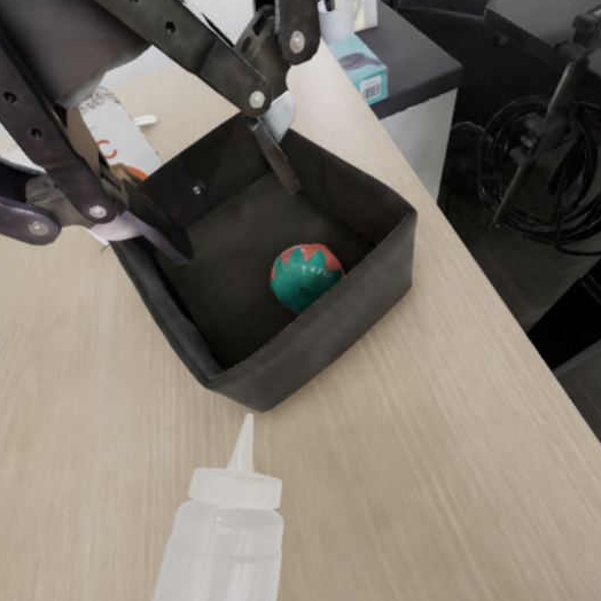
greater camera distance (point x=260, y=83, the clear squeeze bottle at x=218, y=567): The clear squeeze bottle at x=218, y=567.
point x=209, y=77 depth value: 9.3 cm.
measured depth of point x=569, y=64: 26.6 cm.
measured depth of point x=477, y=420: 16.9 cm.
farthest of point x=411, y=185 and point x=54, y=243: Point x=54, y=243.
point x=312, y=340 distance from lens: 16.4 cm.
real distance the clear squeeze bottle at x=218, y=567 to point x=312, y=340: 9.7 cm.
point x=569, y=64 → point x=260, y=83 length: 31.7 cm.
